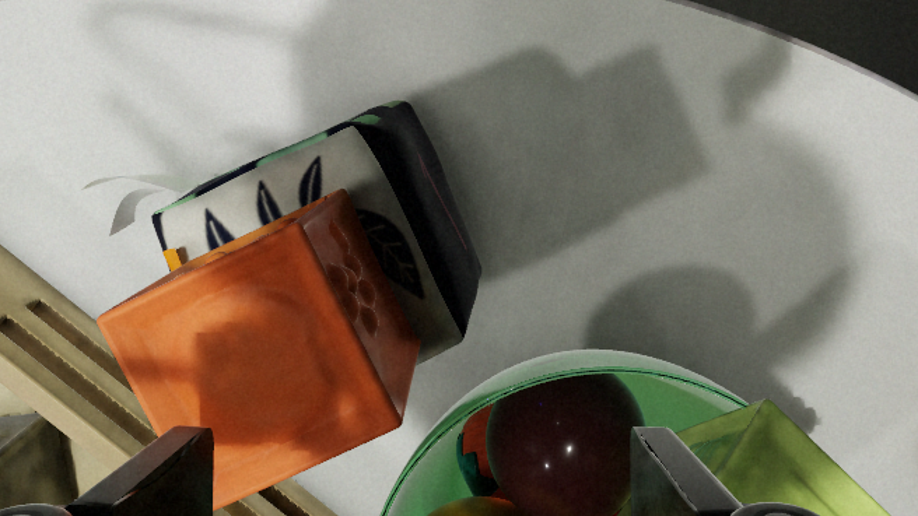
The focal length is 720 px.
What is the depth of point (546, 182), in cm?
29.5
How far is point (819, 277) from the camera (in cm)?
29.6
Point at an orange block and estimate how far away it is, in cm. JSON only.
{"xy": [307, 367], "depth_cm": 16.8}
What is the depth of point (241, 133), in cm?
29.6
